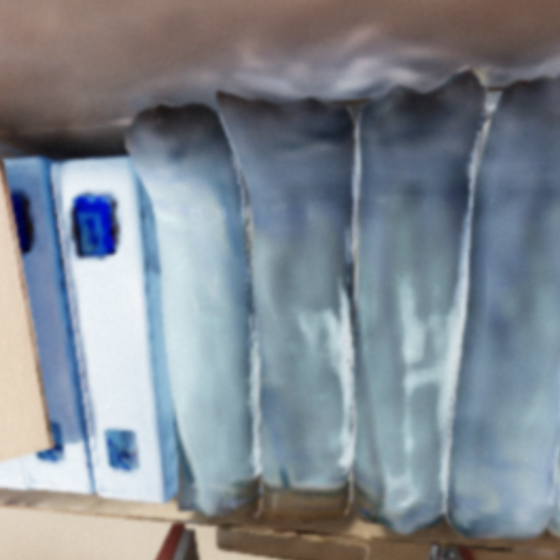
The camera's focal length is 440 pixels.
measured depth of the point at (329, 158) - 4 inches
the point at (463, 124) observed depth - 3 inches
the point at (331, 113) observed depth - 4 inches
